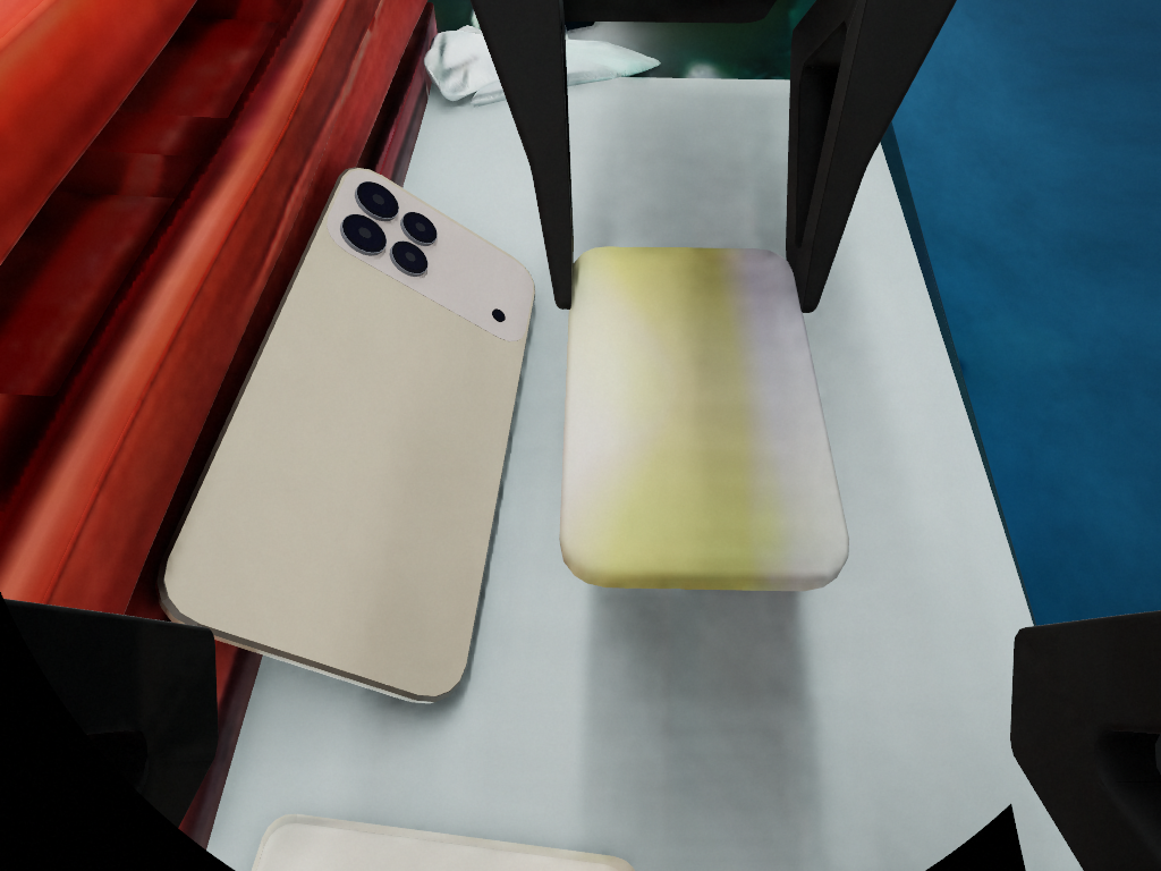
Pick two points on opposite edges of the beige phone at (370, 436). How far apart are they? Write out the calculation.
Real size ≈ 7.8 cm
Endpoints: (242, 384), (499, 489)
Size in pixels = sqrt((499 - 242)^2 + (489 - 384)^2) = 278 px
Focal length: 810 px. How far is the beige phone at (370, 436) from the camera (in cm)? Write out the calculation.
Distance from the camera = focal length * real size / size in pixels = 810 * 7.8 / 278 = 22.7 cm
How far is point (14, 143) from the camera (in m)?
0.15
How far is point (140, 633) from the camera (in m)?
0.07
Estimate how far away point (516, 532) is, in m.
0.24
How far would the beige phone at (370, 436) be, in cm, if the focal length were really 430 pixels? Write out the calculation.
Distance from the camera = focal length * real size / size in pixels = 430 * 7.8 / 278 = 12.1 cm
